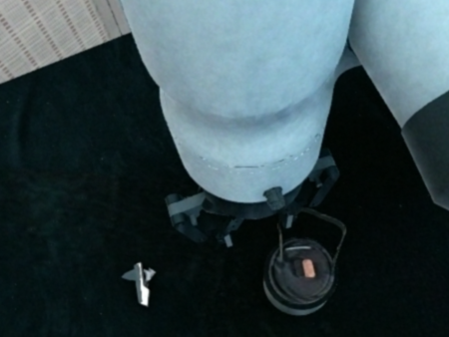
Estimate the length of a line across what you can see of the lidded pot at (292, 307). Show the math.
Actual span ≈ 8.6 cm
Edges: (270, 252), (338, 272)
Span in pixels = √((338 - 270)² + (272 - 252)²) = 71 px
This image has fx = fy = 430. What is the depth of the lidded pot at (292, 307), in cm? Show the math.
Distance from the camera = focal length × actual span / span in pixels = 430 × 8.6 / 71 = 52.1 cm
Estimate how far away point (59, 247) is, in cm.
59.9
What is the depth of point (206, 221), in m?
0.38
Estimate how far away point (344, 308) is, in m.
0.57
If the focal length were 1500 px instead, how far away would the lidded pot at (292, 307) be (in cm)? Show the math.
Distance from the camera = focal length × actual span / span in pixels = 1500 × 8.6 / 71 = 181.7 cm
